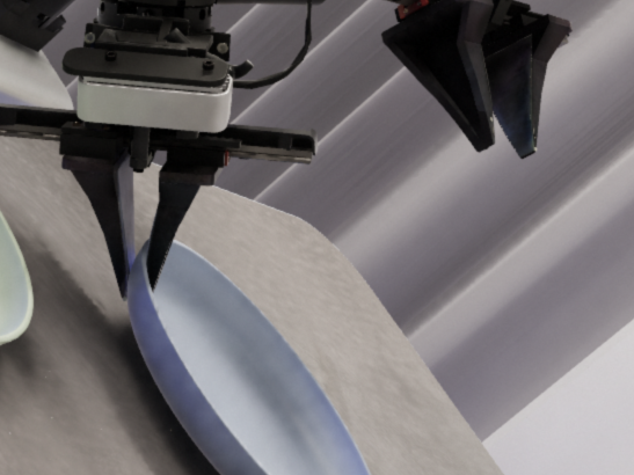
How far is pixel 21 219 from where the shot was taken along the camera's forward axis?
1048 mm

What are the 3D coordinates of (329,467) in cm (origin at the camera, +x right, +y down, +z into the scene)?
(0.7, 12.7, 111.8)

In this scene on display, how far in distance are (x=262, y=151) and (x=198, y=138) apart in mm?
34

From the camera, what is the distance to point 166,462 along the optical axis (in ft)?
3.205

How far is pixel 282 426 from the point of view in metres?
1.121

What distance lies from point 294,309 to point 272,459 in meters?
0.271

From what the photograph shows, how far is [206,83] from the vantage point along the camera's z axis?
92.6cm

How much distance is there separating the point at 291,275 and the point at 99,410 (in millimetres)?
438

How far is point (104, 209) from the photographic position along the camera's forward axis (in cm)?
101.5

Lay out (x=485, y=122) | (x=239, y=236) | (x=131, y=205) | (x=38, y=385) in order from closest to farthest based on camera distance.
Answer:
(x=38, y=385)
(x=131, y=205)
(x=485, y=122)
(x=239, y=236)

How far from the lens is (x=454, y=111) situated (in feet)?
3.679

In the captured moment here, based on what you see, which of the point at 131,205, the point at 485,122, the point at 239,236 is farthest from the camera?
the point at 239,236

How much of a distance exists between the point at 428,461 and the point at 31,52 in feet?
1.212

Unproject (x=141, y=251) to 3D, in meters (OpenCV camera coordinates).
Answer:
(-0.088, 0.007, 1.022)

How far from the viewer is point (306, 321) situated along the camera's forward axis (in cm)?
133.3

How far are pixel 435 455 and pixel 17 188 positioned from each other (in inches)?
15.95

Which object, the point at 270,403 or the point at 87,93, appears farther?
the point at 270,403

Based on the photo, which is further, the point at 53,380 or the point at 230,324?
the point at 230,324

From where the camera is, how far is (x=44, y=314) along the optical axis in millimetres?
984

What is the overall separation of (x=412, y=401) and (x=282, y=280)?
132mm

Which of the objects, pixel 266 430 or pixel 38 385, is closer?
pixel 38 385

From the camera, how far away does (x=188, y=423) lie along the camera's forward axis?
0.967 m

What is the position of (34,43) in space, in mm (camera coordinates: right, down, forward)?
(-174, -119, 1253)
